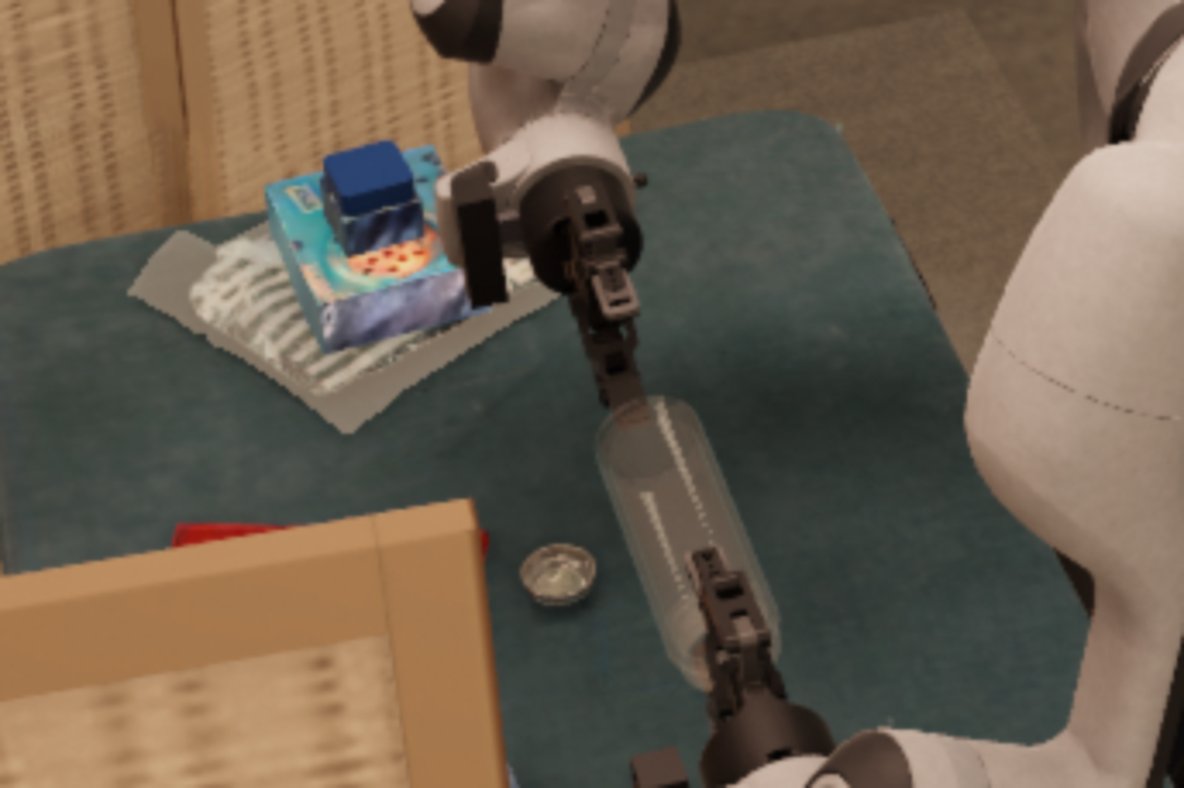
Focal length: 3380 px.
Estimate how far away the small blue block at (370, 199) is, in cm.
259.2
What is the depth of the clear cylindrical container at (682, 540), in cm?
195.7
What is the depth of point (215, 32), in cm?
286.4
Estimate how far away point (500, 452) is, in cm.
244.5
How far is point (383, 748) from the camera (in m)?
1.049
